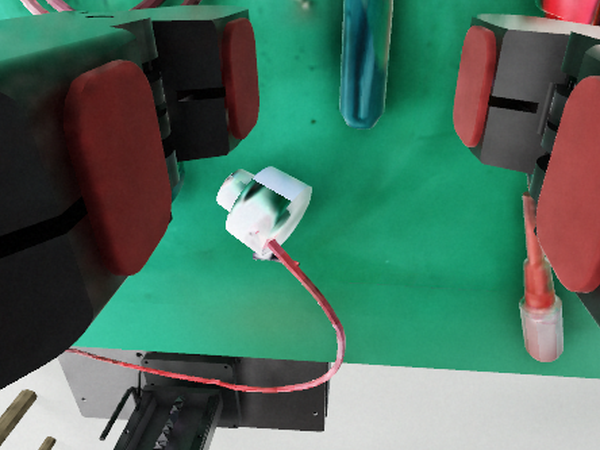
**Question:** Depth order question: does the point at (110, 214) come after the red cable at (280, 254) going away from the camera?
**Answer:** No

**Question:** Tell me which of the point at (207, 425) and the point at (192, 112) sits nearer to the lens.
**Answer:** The point at (192, 112)

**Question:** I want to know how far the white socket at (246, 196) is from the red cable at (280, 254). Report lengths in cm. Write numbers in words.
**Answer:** Three centimetres

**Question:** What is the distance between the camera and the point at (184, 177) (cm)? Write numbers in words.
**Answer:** Twenty-two centimetres

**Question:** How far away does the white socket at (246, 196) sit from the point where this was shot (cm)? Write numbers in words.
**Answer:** Eighteen centimetres

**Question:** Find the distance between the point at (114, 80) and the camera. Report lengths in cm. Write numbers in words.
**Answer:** Seven centimetres

